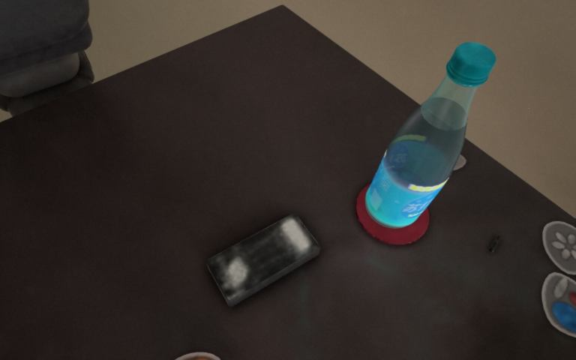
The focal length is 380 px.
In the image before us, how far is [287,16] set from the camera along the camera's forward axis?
0.698 meters

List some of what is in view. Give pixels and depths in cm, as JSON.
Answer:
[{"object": "water bottle", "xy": [406, 169], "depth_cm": 35.9}]

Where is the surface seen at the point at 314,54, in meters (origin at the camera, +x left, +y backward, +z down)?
(-0.045, -0.639, -0.212)

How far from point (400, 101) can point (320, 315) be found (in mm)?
351

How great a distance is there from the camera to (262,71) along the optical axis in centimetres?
60.8

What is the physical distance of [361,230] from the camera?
1.489 feet

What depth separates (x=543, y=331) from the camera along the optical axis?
0.397m

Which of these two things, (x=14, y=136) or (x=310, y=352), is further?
(x=14, y=136)

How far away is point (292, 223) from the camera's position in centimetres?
43.5

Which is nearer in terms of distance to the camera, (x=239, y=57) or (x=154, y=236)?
(x=154, y=236)

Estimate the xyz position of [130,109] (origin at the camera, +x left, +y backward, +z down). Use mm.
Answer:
(228, -547, -101)

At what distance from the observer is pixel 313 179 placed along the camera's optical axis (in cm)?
49.3

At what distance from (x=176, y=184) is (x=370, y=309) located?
0.275 m

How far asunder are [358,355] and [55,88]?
77.1 centimetres

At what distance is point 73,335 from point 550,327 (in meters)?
0.488

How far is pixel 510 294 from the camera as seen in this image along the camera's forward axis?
16.44 inches

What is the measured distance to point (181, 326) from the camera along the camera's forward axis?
0.383 metres
